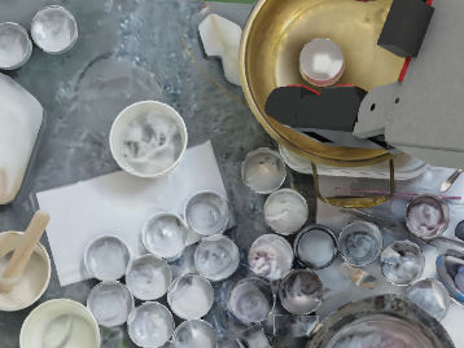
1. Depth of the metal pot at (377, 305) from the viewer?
1.43 m
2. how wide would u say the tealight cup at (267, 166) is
0.04 m
